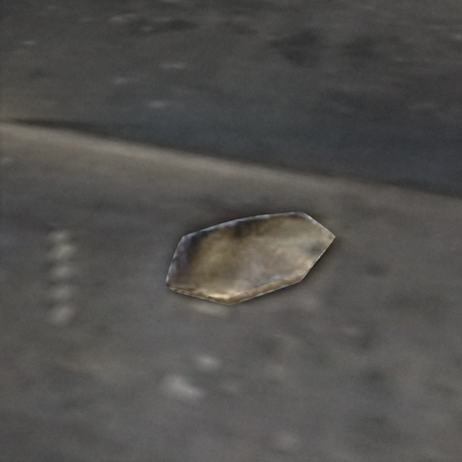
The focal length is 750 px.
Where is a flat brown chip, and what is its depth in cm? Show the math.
Location: (240, 267)
Edges: (165, 283), (329, 230)
Span in pixels = sqrt((329 - 165)^2 + (283 - 230)^2) = 172 px
Physical span ≈ 5.3 cm
Depth = focal length * physical span / span in pixels = 750 * 5.3 / 172 = 23.1 cm
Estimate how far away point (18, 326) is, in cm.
22.1
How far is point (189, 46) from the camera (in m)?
0.33
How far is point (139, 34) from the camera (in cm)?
34.4
